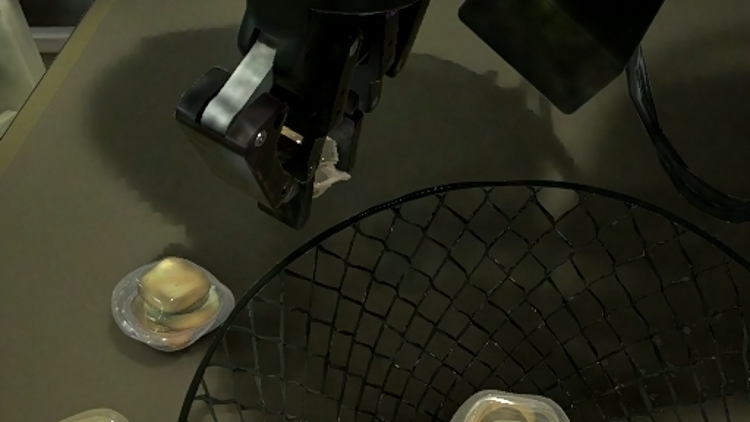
The packaged snack near x=161, y=296 is roughly 3.6 cm across.
